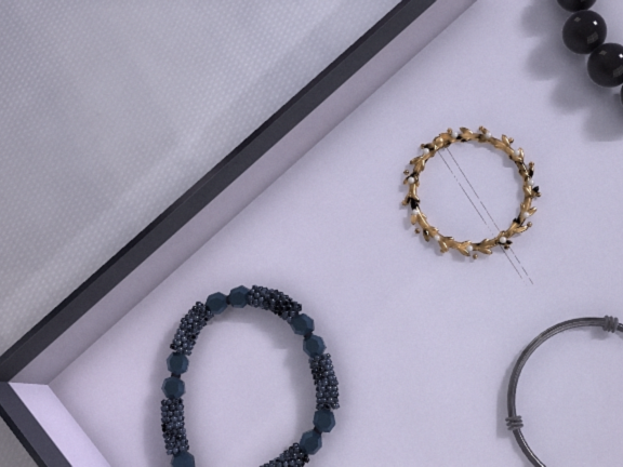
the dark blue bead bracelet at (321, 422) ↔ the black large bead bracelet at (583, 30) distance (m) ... 0.153
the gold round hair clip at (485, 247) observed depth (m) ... 0.260
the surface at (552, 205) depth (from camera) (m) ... 0.262
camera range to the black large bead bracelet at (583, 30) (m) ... 0.259
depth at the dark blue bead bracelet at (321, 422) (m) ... 0.250
